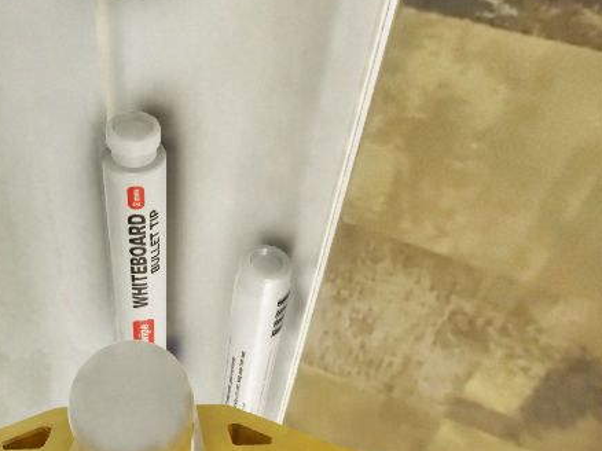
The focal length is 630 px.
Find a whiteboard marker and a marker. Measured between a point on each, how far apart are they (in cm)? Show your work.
Whiteboard marker: pixel (250, 369), depth ≈ 18.6 cm
Marker: pixel (113, 400), depth ≈ 7.3 cm
Difference in the image plane ≈ 3.2 cm
Depth difference = 18.6 - 7.3 = 11.3 cm
Straight-line distance = sqrt(difference in the image plane^2 + depth difference^2) = sqrt(3.2^2 + 11.3^2) = 11.7 cm
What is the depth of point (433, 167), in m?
1.087
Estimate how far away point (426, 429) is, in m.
1.573
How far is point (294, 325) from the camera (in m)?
0.169
